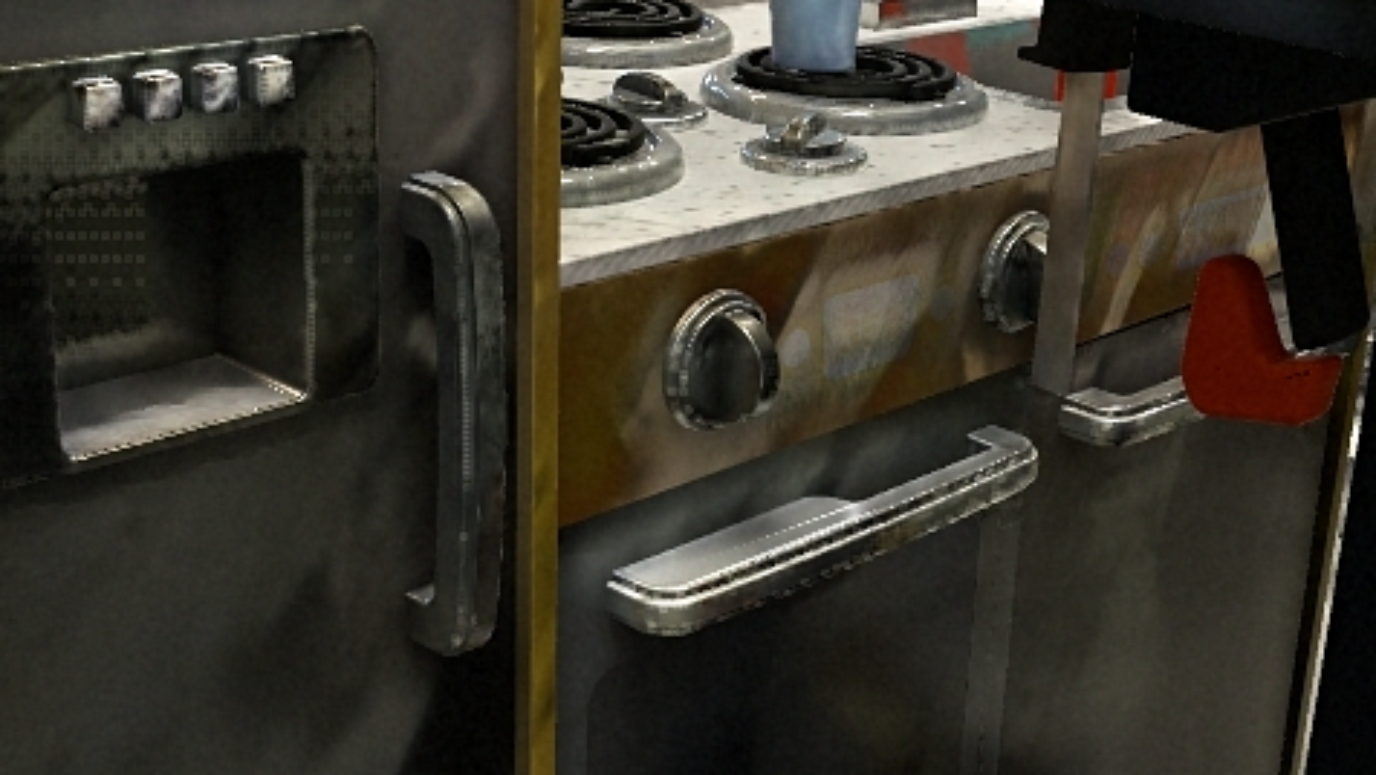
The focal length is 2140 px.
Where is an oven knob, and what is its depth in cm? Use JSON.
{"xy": [747, 383], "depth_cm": 79.6}
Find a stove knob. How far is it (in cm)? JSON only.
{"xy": [805, 143], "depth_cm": 87.7}
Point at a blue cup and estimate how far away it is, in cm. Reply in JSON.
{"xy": [813, 36], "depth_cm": 96.8}
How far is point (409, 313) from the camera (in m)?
0.699
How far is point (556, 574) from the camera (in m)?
0.773
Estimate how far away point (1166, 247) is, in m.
1.049
